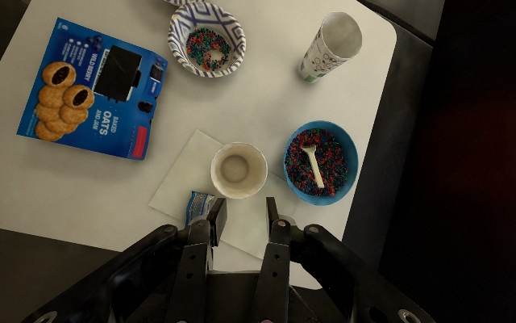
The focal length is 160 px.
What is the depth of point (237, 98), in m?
0.359
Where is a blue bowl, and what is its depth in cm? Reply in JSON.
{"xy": [330, 127], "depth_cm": 34.4}
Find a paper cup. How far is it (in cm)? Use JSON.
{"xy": [235, 164], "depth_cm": 34.6}
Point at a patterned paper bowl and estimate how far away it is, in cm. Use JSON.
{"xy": [194, 13], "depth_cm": 31.6}
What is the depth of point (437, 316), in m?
0.542
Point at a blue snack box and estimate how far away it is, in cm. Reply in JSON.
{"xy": [105, 106], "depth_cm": 26.6}
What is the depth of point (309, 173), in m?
0.367
